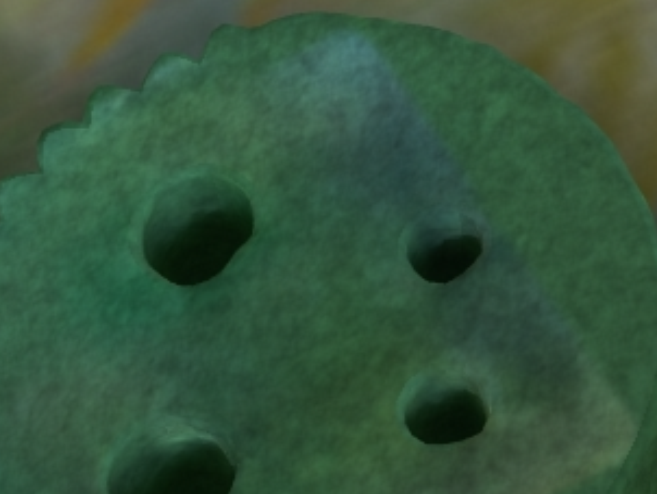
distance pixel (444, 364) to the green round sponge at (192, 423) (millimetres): 31
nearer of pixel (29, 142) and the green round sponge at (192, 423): green round sponge at (192, 423)
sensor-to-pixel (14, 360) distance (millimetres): 404
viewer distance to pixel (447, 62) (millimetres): 410
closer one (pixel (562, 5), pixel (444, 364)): pixel (444, 364)
